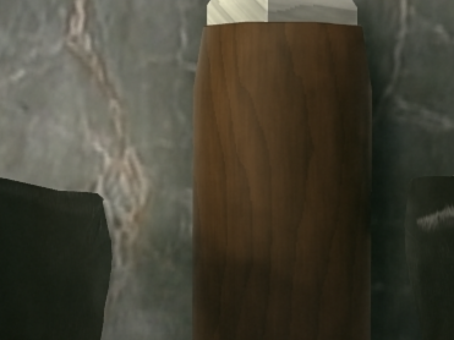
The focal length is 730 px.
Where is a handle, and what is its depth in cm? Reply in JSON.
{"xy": [290, 118], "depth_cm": 10.2}
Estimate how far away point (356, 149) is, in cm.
10.7
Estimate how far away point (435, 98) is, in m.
0.128
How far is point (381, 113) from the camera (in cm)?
12.9
